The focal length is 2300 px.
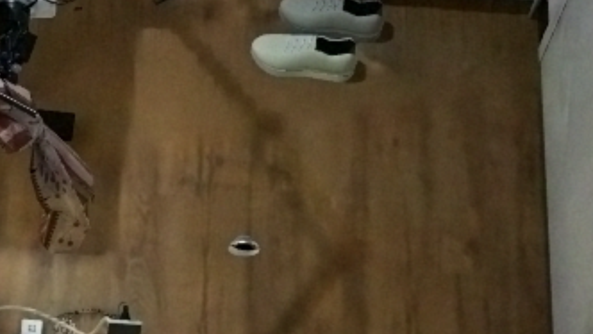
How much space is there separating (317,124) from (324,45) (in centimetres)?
20.4

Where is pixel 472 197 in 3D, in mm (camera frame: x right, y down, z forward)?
(438, 76, 5753)

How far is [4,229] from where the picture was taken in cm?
555.0

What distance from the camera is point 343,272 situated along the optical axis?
5611 millimetres

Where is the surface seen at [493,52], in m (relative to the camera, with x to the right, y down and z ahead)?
(0.509, -0.296, 5.960)

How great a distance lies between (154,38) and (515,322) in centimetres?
116.4

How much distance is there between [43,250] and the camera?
5.54 m

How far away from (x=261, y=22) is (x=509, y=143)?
2.320 ft

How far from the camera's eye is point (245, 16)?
591.8cm

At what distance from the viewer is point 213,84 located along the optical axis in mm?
5812

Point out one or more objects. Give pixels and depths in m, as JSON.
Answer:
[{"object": "red striped cloth", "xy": [61, 197], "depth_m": 4.567}]

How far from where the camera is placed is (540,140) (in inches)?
230.50

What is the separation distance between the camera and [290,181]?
5.71 m

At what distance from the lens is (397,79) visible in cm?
588.7

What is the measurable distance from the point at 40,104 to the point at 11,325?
608mm
